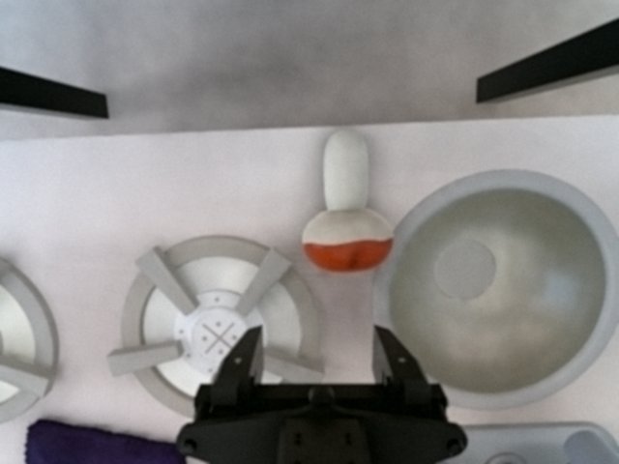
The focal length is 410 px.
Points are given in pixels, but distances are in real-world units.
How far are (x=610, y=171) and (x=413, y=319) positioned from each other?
0.522 feet

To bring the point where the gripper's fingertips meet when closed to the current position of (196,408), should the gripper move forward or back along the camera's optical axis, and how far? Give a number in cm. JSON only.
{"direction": "back", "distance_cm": 4.8}

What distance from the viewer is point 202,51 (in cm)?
79.9

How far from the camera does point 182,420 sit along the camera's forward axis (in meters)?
0.283

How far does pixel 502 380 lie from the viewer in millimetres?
290

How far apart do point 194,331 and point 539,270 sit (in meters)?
0.251

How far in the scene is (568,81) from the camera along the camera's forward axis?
0.544m

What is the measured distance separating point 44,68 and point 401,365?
3.050 ft

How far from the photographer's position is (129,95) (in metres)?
0.815

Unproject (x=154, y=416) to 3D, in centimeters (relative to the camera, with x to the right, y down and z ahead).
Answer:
(-10.7, 12.7, 28.3)

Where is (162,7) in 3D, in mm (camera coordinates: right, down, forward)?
(-280, -429, 783)

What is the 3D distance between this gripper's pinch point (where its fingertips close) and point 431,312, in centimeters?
14.4

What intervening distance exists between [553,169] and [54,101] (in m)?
0.700

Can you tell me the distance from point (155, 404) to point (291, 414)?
179 mm

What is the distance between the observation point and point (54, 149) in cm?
24.7

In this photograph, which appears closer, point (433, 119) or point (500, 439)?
point (500, 439)

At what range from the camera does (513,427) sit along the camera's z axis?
0.277 meters

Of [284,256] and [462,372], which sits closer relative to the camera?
[284,256]

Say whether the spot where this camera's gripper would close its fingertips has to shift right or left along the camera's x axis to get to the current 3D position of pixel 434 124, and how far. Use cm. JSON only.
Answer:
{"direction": "right", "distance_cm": 7.0}

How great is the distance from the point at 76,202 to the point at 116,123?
65.5 centimetres

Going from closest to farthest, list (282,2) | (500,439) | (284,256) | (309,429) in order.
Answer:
1. (309,429)
2. (284,256)
3. (500,439)
4. (282,2)

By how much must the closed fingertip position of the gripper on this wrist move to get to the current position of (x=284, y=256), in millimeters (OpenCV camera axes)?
(-19, -44, 32)

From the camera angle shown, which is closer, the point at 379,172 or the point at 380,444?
the point at 380,444

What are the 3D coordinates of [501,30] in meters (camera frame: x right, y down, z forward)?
(0.369, -0.387, 0.788)

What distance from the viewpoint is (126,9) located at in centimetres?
78.4

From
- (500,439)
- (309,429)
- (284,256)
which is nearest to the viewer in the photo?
(309,429)

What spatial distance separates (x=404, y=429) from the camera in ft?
0.471
